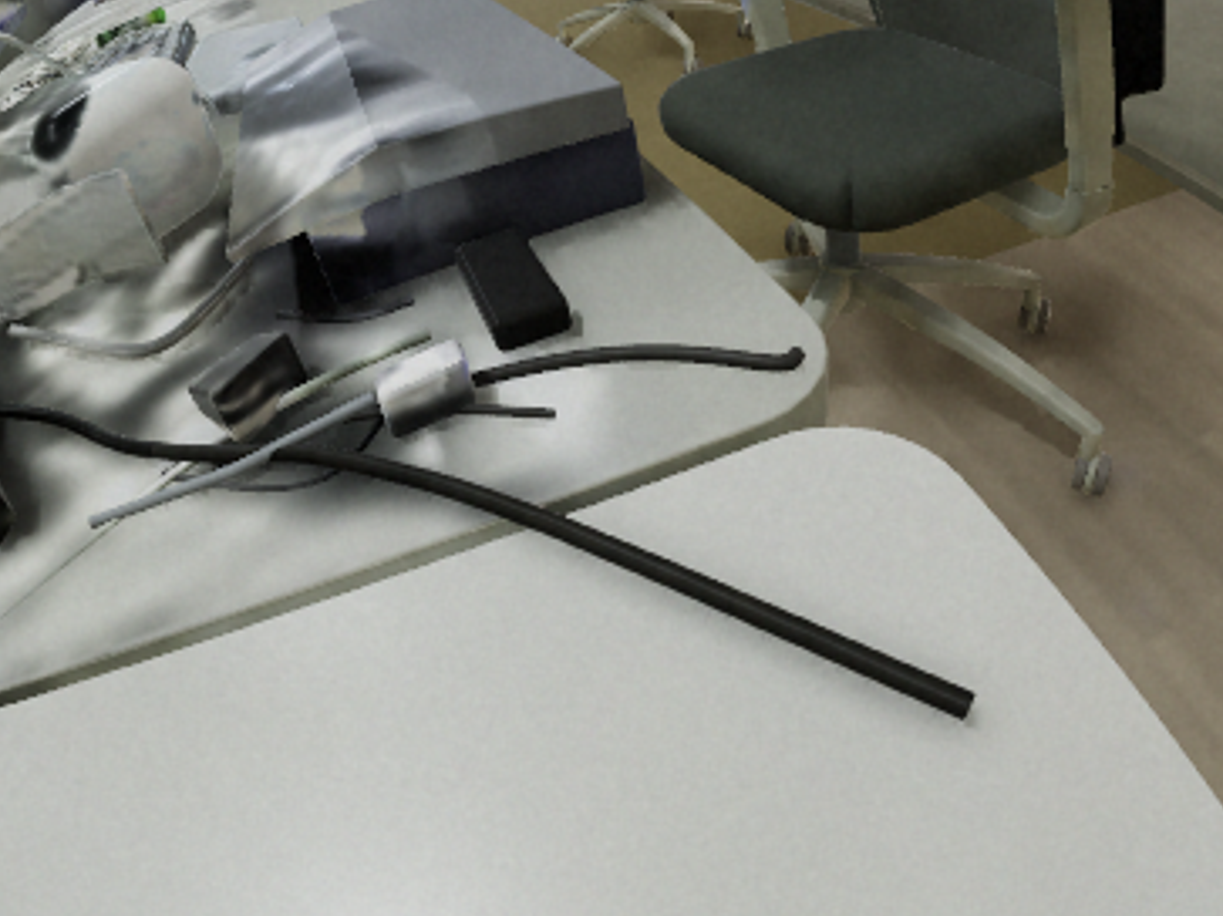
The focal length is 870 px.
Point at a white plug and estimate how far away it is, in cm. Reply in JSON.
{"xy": [412, 395], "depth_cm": 23.9}
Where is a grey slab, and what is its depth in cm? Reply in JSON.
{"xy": [399, 119], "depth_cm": 28.7}
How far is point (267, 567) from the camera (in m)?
0.220
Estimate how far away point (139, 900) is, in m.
0.153
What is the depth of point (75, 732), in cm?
19.0
